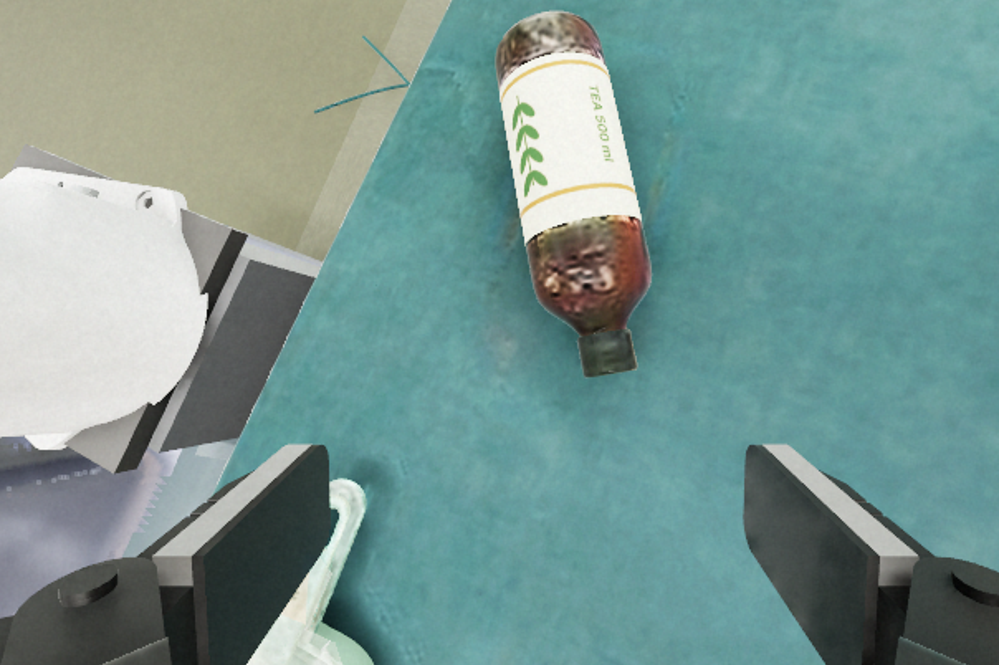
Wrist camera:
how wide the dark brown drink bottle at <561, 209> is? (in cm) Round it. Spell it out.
six centimetres
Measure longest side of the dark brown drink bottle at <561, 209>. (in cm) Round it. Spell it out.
seventeen centimetres
